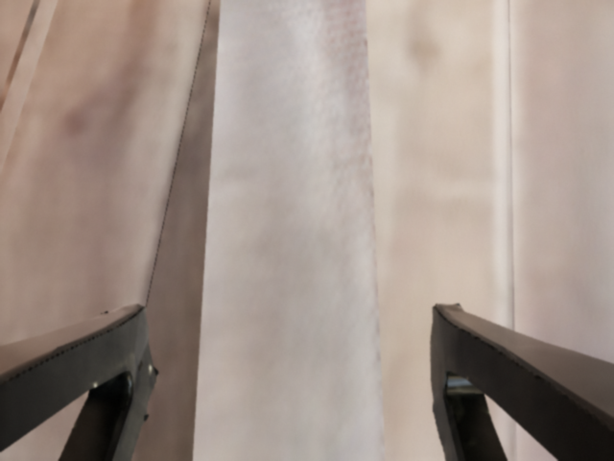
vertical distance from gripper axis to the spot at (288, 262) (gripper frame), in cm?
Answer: 0.3 up
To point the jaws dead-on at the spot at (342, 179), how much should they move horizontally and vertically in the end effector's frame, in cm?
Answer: 1.2 right, then 1.9 up
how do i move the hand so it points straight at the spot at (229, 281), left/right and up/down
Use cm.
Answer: 1.5 left, then 0.0 up
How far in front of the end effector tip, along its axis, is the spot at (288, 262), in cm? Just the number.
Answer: 2.5
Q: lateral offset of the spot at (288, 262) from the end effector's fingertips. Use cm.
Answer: 0.1 left
